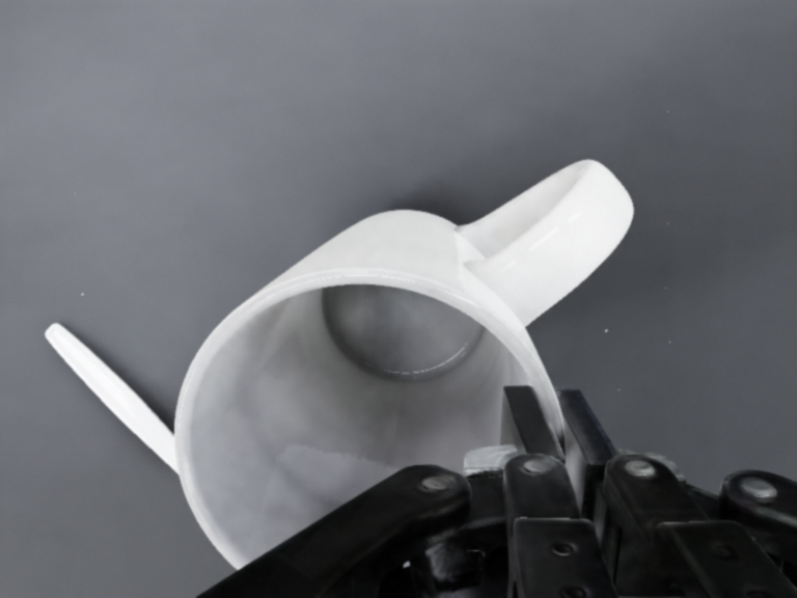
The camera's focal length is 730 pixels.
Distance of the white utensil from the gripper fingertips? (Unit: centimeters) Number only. 21.2
